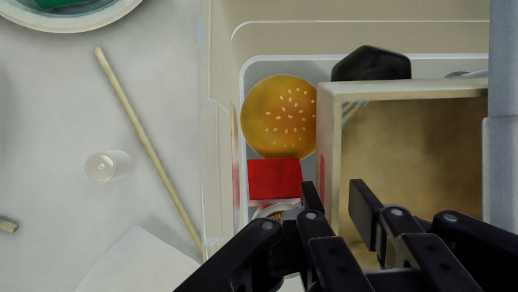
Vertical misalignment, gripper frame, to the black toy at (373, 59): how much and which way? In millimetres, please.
72 millimeters up
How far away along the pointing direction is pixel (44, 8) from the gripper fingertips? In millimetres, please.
82 millimeters
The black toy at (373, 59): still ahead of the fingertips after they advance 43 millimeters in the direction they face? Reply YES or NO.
YES
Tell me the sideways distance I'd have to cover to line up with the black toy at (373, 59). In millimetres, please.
36 millimeters to the right
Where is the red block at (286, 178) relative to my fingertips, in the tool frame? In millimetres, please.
20 millimeters to the left, 10 millimeters down, 47 millimeters forward
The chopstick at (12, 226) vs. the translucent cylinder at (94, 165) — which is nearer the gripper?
the translucent cylinder
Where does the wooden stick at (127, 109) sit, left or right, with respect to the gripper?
left
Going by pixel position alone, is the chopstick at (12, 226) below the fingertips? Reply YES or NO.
YES
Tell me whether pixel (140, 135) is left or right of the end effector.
left
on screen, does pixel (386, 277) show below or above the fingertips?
below
